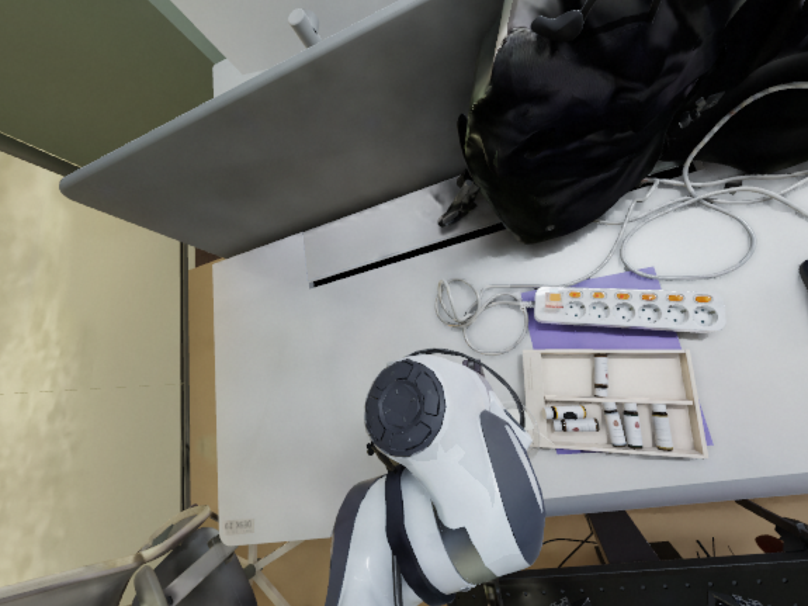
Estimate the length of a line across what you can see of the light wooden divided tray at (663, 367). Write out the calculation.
Physical size ≈ 18.5 cm
Edge pixels: (615, 350), (615, 452)
Apparent size = 452 - 350 = 102 px
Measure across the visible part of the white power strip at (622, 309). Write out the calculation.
Physical size ≈ 7.3 cm
Edge pixels: (622, 327), (623, 289)
Apparent size = √((623 - 622)² + (327 - 289)²) = 38 px
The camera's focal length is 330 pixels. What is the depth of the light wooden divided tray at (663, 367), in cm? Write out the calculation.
Depth = focal length × physical size / apparent size = 330 × 18.5 / 102 = 59.9 cm
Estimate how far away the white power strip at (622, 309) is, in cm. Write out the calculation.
Depth = focal length × physical size / apparent size = 330 × 7.3 / 38 = 63.4 cm
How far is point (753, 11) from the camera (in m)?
0.45
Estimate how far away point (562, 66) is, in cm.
41.6
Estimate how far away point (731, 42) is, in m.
0.48
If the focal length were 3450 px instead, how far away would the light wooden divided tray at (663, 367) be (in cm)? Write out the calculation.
Depth = focal length × physical size / apparent size = 3450 × 18.5 / 102 = 625.7 cm
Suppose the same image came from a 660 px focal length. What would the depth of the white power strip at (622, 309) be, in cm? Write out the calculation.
Depth = focal length × physical size / apparent size = 660 × 7.3 / 38 = 126.8 cm
